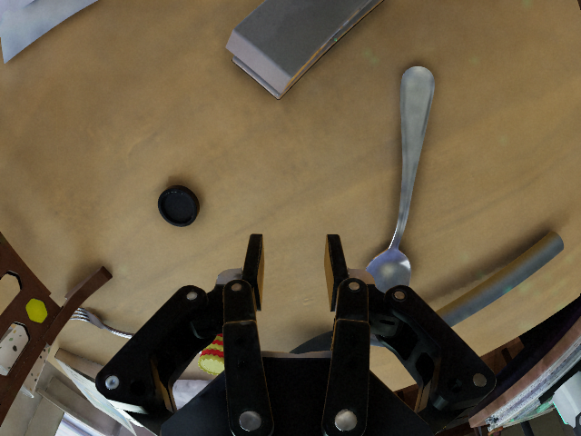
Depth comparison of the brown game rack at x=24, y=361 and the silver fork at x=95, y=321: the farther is the silver fork.
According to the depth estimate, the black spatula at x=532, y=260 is 19.1 cm from the camera.
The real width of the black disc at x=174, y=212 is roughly 3.1 cm.
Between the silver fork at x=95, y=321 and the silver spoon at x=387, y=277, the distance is 32.4 cm.
